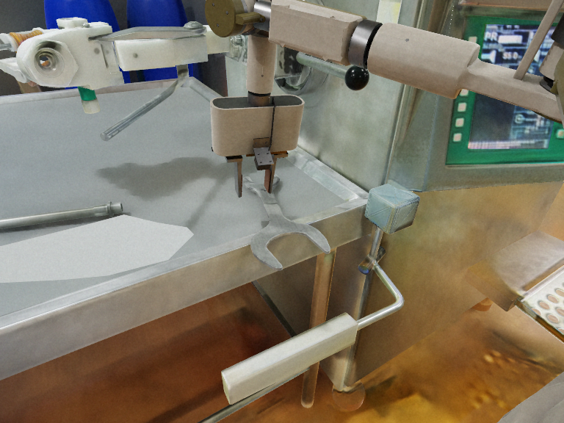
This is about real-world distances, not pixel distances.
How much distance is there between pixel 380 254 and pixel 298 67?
458 millimetres

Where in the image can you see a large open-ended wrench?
(260, 249)

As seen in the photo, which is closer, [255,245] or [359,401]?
[255,245]

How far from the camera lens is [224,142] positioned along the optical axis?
56.7 cm

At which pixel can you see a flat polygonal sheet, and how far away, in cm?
(39, 258), 59.8 cm

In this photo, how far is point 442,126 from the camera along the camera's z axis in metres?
0.63

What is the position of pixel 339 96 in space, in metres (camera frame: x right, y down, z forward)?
(0.126, -0.252, 0.779)

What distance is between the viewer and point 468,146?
64.6cm

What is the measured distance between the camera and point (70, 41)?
67.0 centimetres

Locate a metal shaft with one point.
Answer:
(97, 211)

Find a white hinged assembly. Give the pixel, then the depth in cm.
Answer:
(208, 42), 84.6 cm

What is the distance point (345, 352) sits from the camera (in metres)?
1.10

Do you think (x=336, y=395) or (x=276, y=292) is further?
(x=276, y=292)

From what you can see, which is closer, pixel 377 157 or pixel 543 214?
pixel 377 157

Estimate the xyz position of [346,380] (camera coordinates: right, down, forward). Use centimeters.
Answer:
(21.5, 56.4, 118.8)

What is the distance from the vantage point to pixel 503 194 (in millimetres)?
1061

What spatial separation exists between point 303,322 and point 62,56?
108.3 cm

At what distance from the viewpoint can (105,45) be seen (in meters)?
0.72

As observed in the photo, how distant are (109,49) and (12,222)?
0.39 m

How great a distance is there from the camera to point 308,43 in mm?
407

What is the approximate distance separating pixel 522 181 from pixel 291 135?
0.46 m
